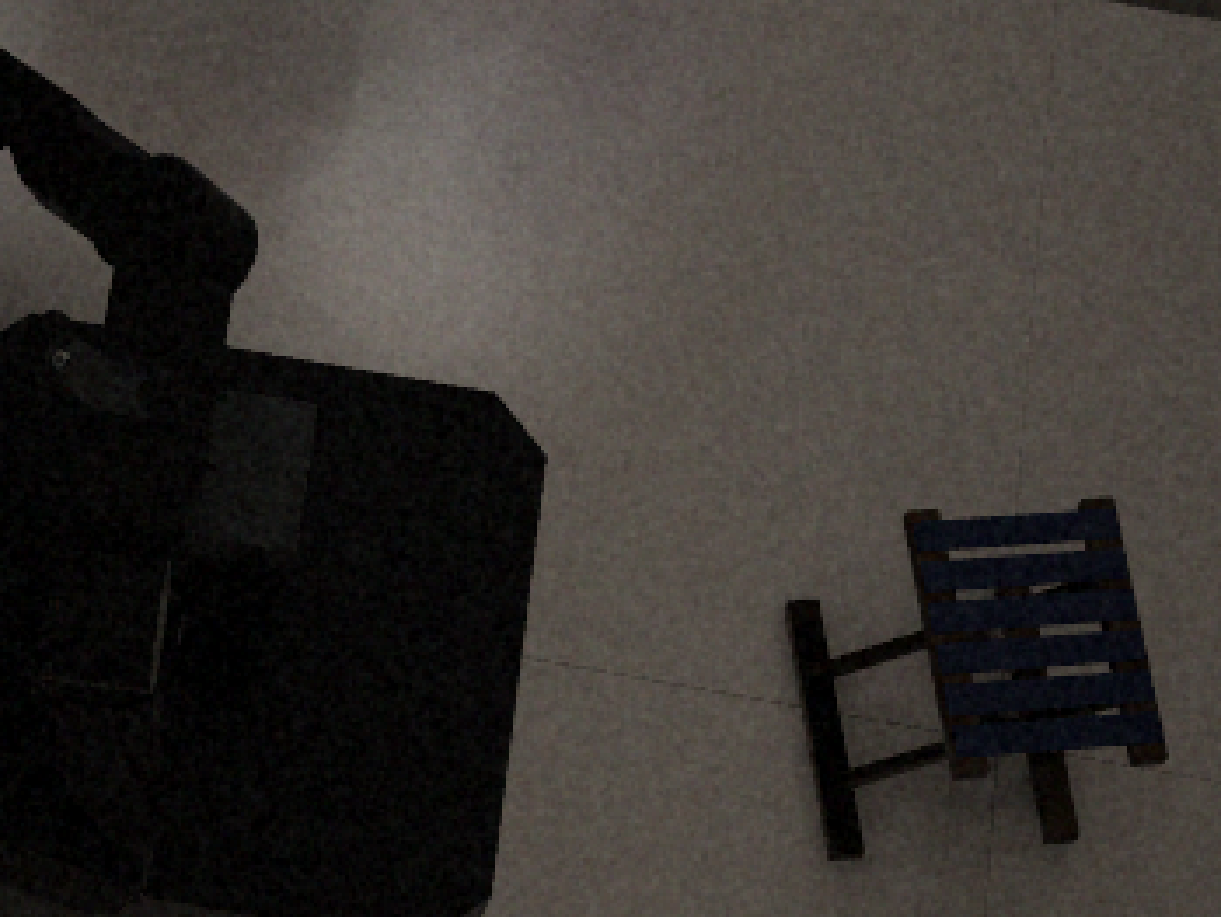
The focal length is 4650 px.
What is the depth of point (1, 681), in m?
4.595
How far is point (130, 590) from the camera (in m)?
4.125
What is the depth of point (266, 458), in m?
4.317
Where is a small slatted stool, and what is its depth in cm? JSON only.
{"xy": [982, 706], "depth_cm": 467.3}
